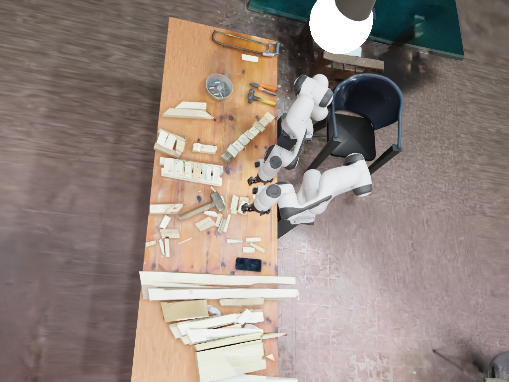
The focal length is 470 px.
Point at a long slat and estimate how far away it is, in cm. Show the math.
Pixel: (245, 280)
Edges: (140, 278), (295, 280)
Size in the image = sqrt((295 - 140)^2 + (280 - 278)^2) = 155 px
Real size ≈ 88.0 cm
Distance from the camera = focal length * real size / size in the image = 470 * 88.0 / 155 = 266.8 cm
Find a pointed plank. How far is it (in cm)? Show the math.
Pixel: (204, 115)
Edges: (164, 112), (210, 114)
Size in the image = sqrt((210 - 164)^2 + (114 - 112)^2) = 46 px
Real size ≈ 28.4 cm
Distance from the camera = focal length * real size / size in the image = 470 * 28.4 / 46 = 290.2 cm
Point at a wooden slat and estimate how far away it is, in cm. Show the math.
Pixel: (178, 313)
Edges: (162, 312), (207, 307)
Size in the image = sqrt((207 - 162)^2 + (312 - 307)^2) = 45 px
Real size ≈ 23.8 cm
Distance from the camera = focal length * real size / size in the image = 470 * 23.8 / 45 = 248.6 cm
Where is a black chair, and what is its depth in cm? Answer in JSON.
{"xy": [381, 108], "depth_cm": 373.0}
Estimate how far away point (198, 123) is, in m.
2.924
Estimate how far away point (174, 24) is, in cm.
311.5
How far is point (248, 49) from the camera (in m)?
3.198
